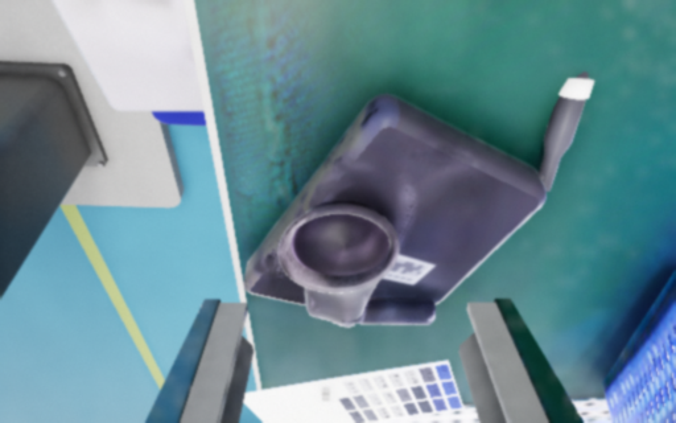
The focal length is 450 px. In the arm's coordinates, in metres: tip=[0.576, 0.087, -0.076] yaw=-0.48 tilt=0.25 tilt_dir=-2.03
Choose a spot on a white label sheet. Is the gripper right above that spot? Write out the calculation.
White label sheet: at (362, 398)
Going straight down, the gripper lands at: (353, 252)
Offset right in the image ≈ 0.014 m
Offset up in the image ≈ -0.229 m
Image right, in the arm's axes = (cos(yaw), sin(yaw)) = (cos(-0.48), sin(-0.48)) = (0.887, -0.462)
Image up, in the arm's axes = (-sin(yaw), cos(yaw)) = (0.462, 0.887)
Move = offset right * image right + offset up * image up = 0.014 * (0.887, -0.462) + (-0.229) * (0.462, 0.887) = (-0.093, -0.210) m
New position = tip + move = (0.576, 0.087) + (-0.093, -0.210) = (0.483, -0.123) m
Distance to move = sqrt((-0.093)^2 + (-0.210)^2) = 0.230 m
Lined up (within 0.02 m)? 0.230 >= 0.02, so no
